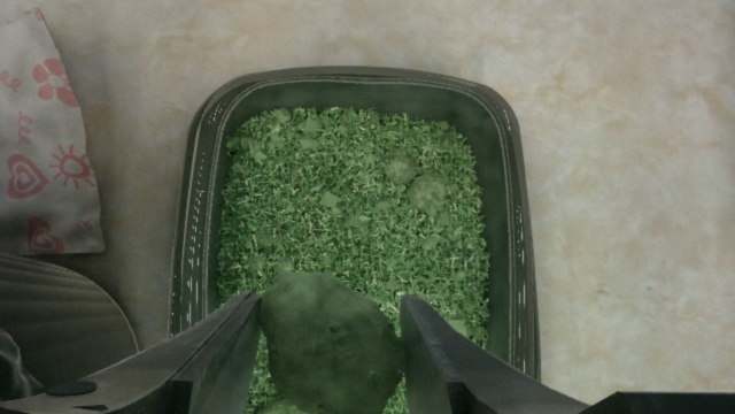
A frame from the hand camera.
How far should the end effector advance along its axis to be level with the litter box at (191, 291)? 4 inches
What lateral correction lines the TCP up with the litter box? Left 4 inches
